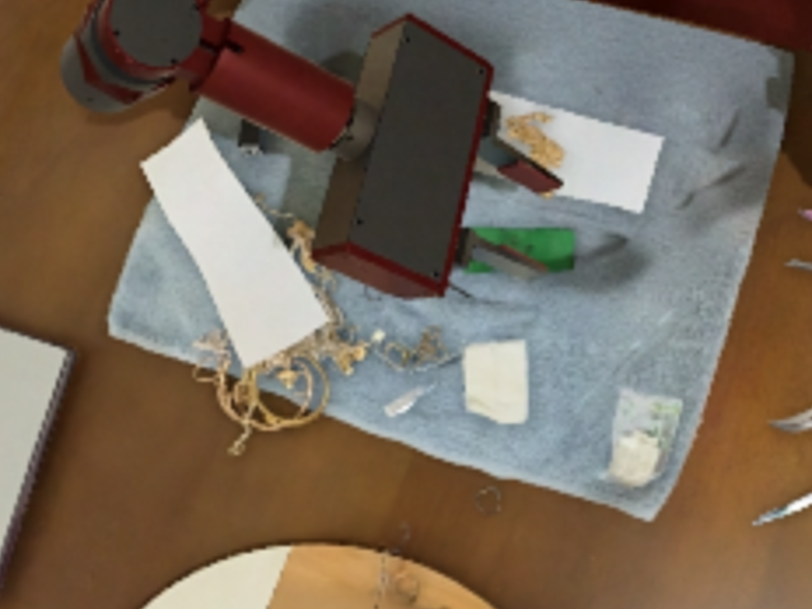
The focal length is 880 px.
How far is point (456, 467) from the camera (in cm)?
62.3
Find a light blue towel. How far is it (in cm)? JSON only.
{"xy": [680, 253], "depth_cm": 63.4}
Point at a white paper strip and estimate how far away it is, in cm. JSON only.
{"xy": [194, 208], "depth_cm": 74.6}
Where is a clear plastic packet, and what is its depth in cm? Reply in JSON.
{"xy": [645, 460], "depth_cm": 57.1}
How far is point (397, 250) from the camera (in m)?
0.500
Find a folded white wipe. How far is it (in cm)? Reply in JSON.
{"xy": [491, 397], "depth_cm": 62.5}
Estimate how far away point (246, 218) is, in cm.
73.3
